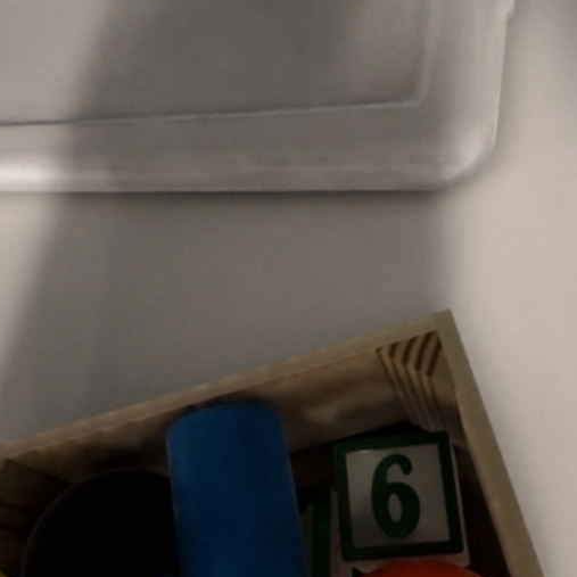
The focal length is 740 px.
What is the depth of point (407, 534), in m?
0.176
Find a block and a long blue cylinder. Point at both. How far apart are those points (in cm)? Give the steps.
Block: at (397, 519), depth ≈ 17.9 cm
Long blue cylinder: at (252, 540), depth ≈ 15.8 cm
Offset in the image plane ≈ 3.5 cm
Depth offset = 17.9 - 15.8 = 2.1 cm
Total distance = sqrt(offset in the image plane^2 + depth offset^2) = sqrt(3.5^2 + 2.1^2) = 4.1 cm
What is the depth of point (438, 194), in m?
0.247
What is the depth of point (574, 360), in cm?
21.5
